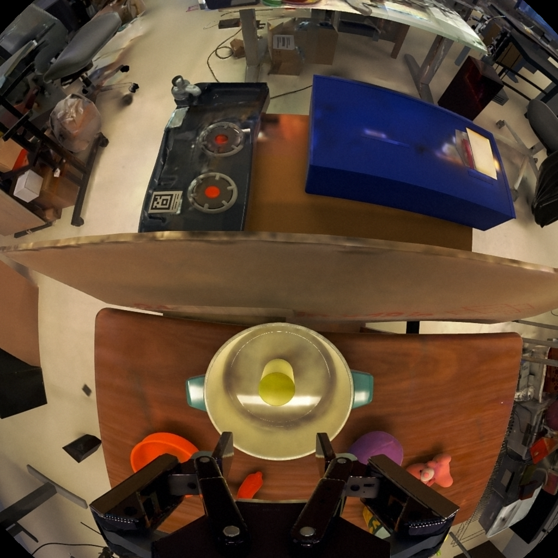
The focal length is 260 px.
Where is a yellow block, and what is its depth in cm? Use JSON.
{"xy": [276, 387], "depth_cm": 19.1}
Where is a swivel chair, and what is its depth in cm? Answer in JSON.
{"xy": [531, 153], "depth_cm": 90.0}
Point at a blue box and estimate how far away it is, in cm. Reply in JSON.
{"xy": [346, 145], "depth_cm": 33.6}
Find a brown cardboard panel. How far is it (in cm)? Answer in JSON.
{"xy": [437, 285], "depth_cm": 14.8}
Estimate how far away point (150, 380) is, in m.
0.252
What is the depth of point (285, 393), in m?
0.191
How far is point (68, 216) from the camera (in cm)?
109.3
